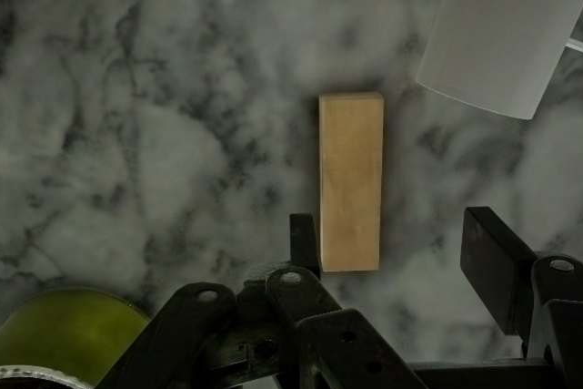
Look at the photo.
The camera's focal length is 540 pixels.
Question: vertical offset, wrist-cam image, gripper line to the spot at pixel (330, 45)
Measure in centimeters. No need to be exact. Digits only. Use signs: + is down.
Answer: -5

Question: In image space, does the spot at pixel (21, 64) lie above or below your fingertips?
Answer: above

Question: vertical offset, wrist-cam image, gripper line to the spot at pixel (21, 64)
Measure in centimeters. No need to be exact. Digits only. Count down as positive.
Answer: -4

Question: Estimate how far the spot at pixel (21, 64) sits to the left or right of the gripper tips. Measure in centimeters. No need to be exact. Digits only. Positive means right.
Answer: -14

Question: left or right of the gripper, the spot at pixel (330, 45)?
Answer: left

